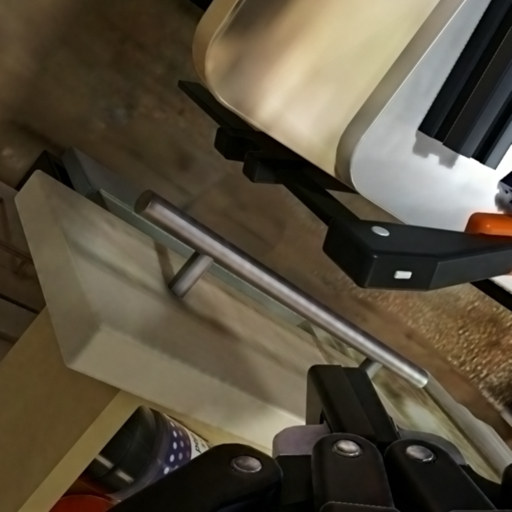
**Question:** what's the forward distance to the point at <431, 212> from the fingertips along the gripper's pointing direction
**Answer:** Along where the gripper points, the separation between its tips and the point at <431, 212> is 14.3 centimeters.

**Question:** Which way should the end effector shift to line up with the point at <431, 212>, left or right?
**Answer:** In this image, the point at <431, 212> sits on the gripper's right.

**Question:** Which ways, and how much each, should the gripper shift so its fingertips land on the point at <254, 269>?
**Answer:** Along the gripper's own axes, the point at <254, 269> is offset from the fingertips by 1.1 centimeters to the left, 0.0 centimeters up and 11.6 centimeters forward.

